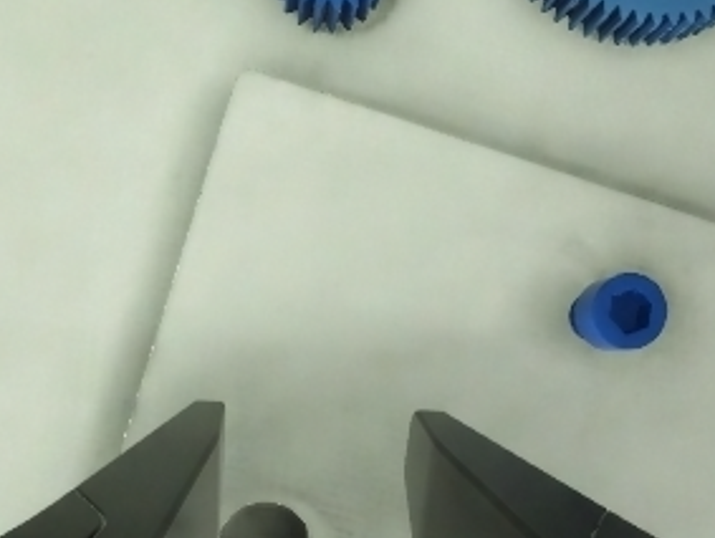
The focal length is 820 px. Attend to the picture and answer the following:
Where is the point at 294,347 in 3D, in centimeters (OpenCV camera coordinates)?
(-1.2, 1.4, 14.7)

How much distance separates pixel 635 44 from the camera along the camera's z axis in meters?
0.17

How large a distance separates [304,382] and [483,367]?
0.03 metres

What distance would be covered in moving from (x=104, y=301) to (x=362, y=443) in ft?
0.19

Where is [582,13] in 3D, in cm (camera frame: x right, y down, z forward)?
(4.1, -4.7, 16.8)

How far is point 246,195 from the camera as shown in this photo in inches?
5.86

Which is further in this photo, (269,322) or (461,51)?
(461,51)

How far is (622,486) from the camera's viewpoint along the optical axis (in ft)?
0.50

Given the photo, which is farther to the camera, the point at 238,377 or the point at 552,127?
the point at 552,127

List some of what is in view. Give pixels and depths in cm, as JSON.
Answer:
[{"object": "small blue fastener", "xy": [630, 311], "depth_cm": 14.5}]

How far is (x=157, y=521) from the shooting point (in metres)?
0.07

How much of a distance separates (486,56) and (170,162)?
6.5cm

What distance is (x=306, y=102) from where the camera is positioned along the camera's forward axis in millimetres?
152

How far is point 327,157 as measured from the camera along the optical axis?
0.498 feet

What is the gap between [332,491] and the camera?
14.4 cm

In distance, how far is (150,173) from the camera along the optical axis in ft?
0.53

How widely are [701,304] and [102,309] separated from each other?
4.41 inches
